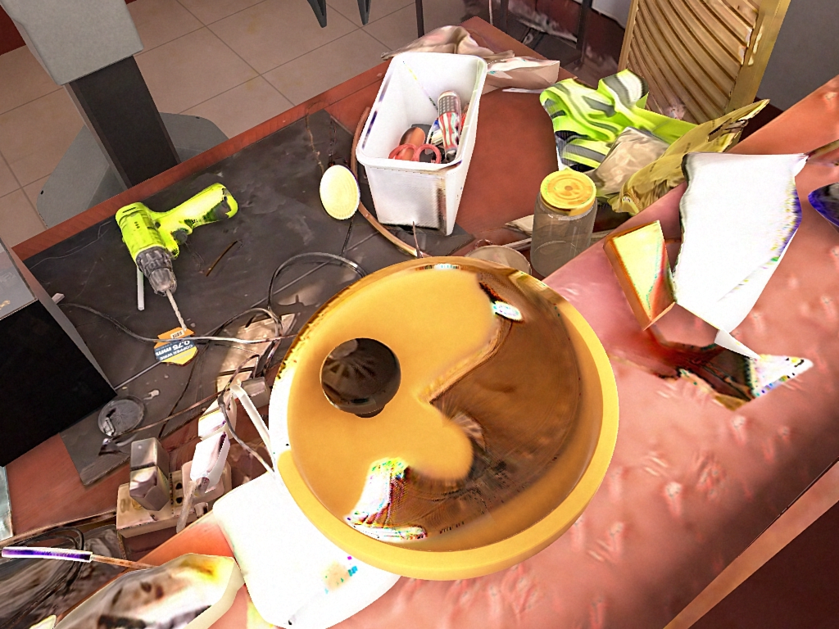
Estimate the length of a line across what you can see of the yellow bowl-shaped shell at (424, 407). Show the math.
Physical span ≈ 25.6 cm
Edges: (292, 341), (595, 493)
Apparent span = √((595 − 292)² + (493 − 341)²) = 339 px
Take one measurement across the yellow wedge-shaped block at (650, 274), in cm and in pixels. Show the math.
Physical span ≈ 4.6 cm
Edges: (620, 284), (670, 268)
Apparent span = √((670 − 620)² + (284 − 268)²) = 52 px
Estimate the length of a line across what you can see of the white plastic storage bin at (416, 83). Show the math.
Physical span ≈ 27.4 cm
Edges: (400, 230), (431, 52)
Apparent span = √((431 − 400)² + (230 − 52)²) = 181 px
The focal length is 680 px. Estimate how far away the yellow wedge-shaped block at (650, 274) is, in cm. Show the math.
Distance = focal length × physical span ÷ apparent span = 680 × 4.6 ÷ 52 = 60.2 cm
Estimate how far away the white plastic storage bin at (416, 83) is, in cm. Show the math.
Distance = focal length × physical span ÷ apparent span = 680 × 27.4 ÷ 181 = 102.9 cm
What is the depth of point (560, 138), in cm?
103.9
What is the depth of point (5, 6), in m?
1.040
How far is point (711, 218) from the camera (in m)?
0.646
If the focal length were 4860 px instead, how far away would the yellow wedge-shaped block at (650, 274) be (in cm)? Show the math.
Distance = focal length × physical span ÷ apparent span = 4860 × 4.6 ÷ 52 = 429.9 cm
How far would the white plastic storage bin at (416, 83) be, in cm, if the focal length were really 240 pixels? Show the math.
Distance = focal length × physical span ÷ apparent span = 240 × 27.4 ÷ 181 = 36.3 cm
